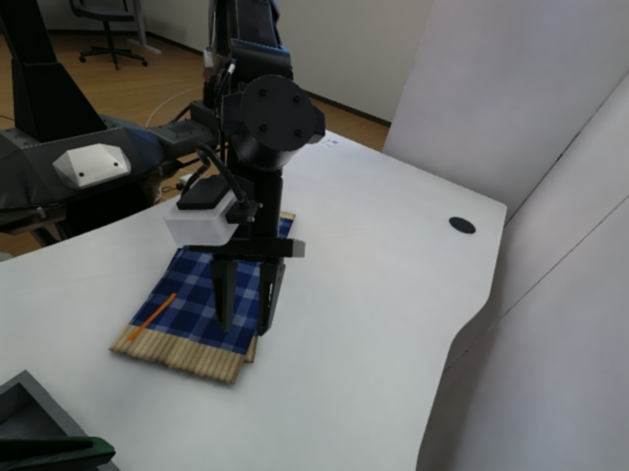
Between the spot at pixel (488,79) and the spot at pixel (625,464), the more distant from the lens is the spot at pixel (488,79).
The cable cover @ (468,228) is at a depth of 635 millimeters.
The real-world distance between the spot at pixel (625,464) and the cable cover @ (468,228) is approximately 508 millimeters.
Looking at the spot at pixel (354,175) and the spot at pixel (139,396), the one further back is the spot at pixel (354,175).
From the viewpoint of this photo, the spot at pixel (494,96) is 690 millimeters away.
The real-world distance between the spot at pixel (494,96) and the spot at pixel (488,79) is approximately 41 millimeters.
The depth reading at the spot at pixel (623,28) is 553 millimeters.
